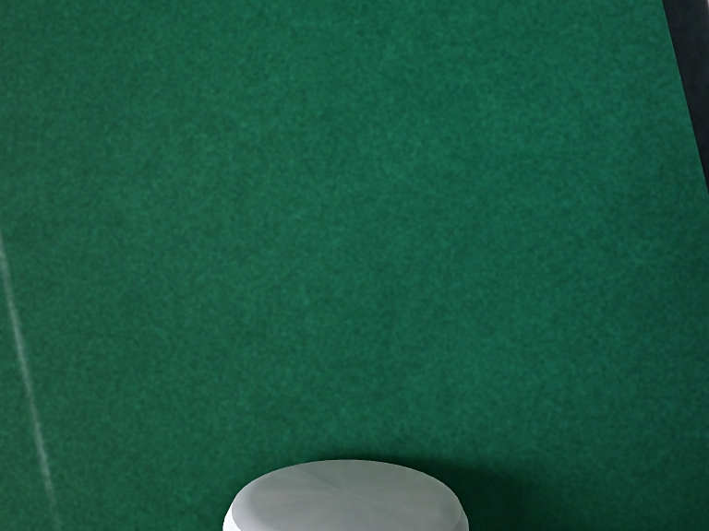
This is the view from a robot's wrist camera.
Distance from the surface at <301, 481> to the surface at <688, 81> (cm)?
about 9.9 centimeters

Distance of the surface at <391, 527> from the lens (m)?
about 0.067 meters

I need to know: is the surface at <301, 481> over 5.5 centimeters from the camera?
yes

